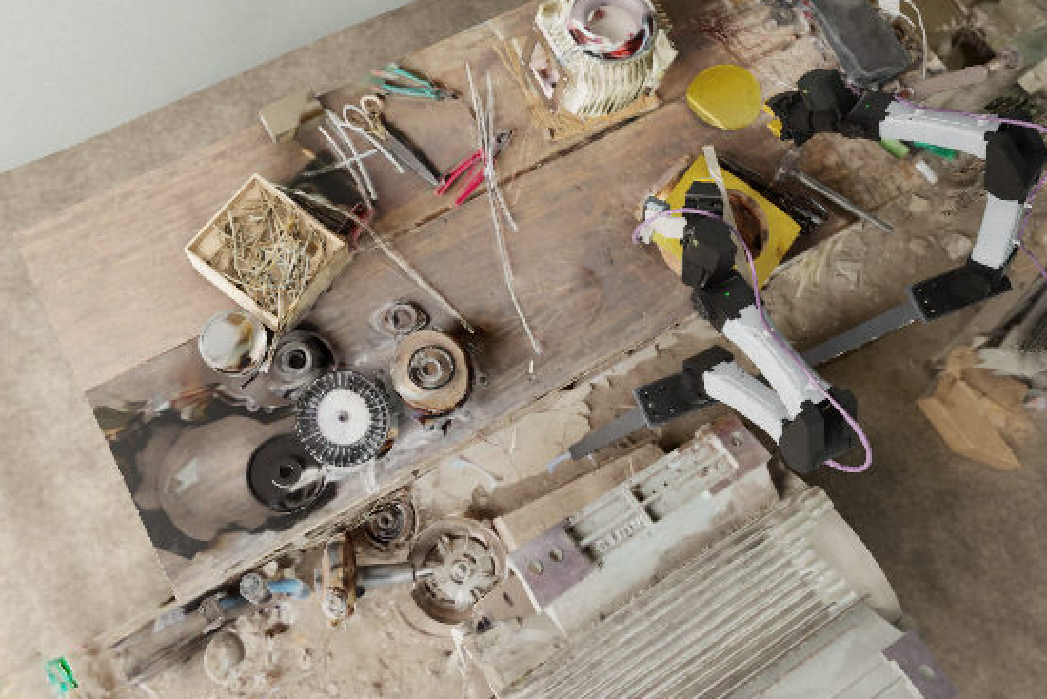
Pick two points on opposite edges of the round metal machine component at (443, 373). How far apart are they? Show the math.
Real span ≈ 17.6 cm
Opposite edges: (386, 392), (475, 363)
Span in pixels = sqrt((475 - 386)^2 + (392 - 363)^2) = 94 px
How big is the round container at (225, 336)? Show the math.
Real span ≈ 12.0 cm
Opposite edges: (198, 343), (266, 343)
Span in pixels = 266 - 198 = 68 px
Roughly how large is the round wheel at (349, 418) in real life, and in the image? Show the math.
Real span ≈ 16.0 cm
Opposite edges: (313, 455), (379, 388)
Span in pixels = sqrt((379 - 313)^2 + (455 - 388)^2) = 94 px
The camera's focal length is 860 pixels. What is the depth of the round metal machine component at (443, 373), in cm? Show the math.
Depth = focal length * real span / span in pixels = 860 * 17.6 / 94 = 161.0 cm
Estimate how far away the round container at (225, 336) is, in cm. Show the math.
Depth = focal length * real span / span in pixels = 860 * 12.0 / 68 = 151.8 cm
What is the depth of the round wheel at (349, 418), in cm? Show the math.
Depth = focal length * real span / span in pixels = 860 * 16.0 / 94 = 146.4 cm
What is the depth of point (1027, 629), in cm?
251.0
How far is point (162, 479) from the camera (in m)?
1.54
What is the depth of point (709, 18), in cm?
193.6
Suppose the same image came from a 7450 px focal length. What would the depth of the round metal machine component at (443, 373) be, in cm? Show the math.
Depth = focal length * real span / span in pixels = 7450 * 17.6 / 94 = 1394.9 cm
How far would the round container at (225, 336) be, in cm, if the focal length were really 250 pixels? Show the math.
Depth = focal length * real span / span in pixels = 250 * 12.0 / 68 = 44.1 cm
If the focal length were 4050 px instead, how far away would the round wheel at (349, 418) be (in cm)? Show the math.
Depth = focal length * real span / span in pixels = 4050 * 16.0 / 94 = 689.4 cm
